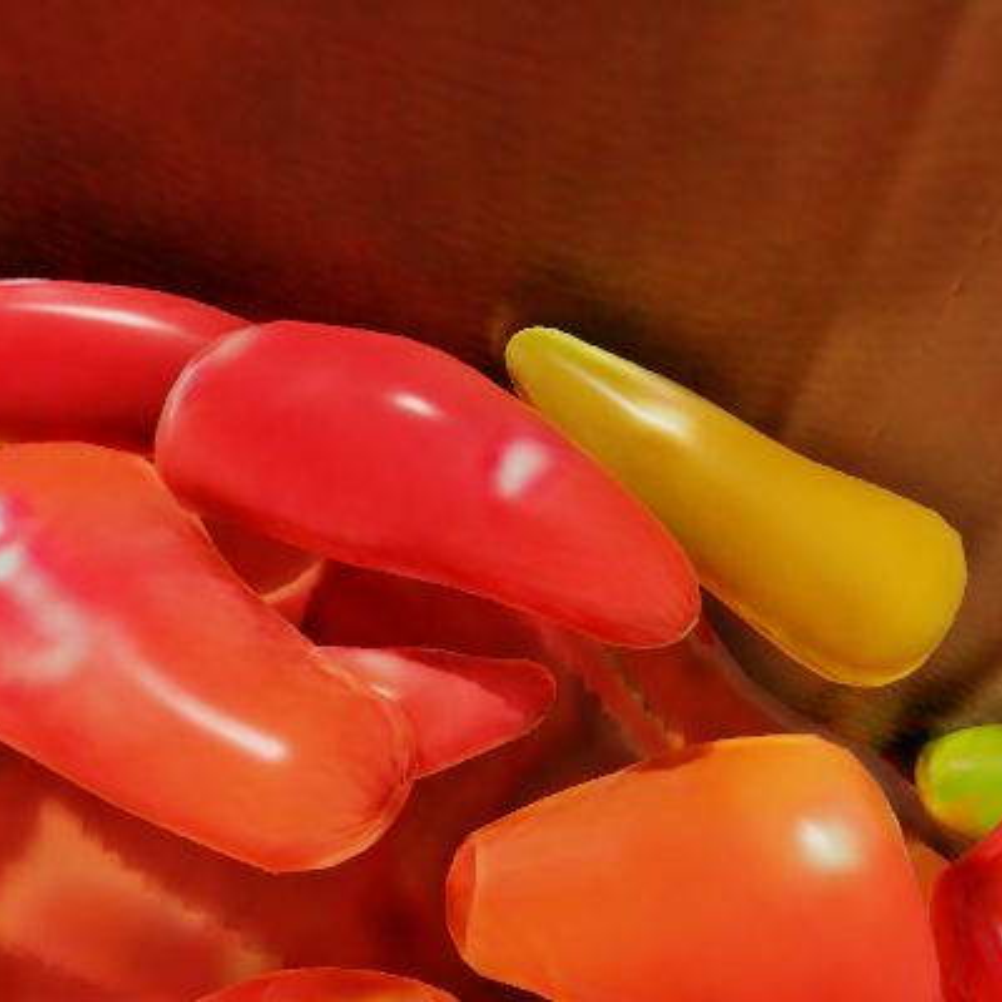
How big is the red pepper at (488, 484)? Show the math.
Physical size ≈ 6.9 cm
Endpoints: (173, 388), (678, 543)
Size in pixels = √((678 − 173)² + (543 − 388)²) = 528 px
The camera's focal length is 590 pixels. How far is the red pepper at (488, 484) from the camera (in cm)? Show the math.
Distance = focal length × physical size / size in pixels = 590 × 6.9 / 528 = 7.7 cm
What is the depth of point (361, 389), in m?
0.075
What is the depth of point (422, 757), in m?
0.081
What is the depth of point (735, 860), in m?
0.068
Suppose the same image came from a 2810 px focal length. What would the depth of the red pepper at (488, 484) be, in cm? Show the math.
Distance = focal length × physical size / size in pixels = 2810 × 6.9 / 528 = 36.7 cm
